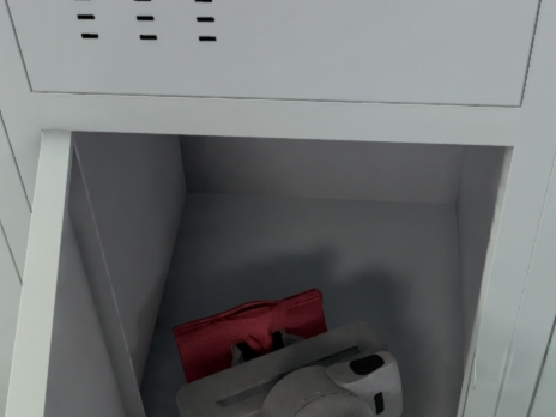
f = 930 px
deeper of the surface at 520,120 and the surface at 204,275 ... The surface at 204,275.
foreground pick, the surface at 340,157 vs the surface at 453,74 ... The surface at 453,74.
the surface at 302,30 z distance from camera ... 52.4 cm.
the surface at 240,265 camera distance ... 112.4 cm.
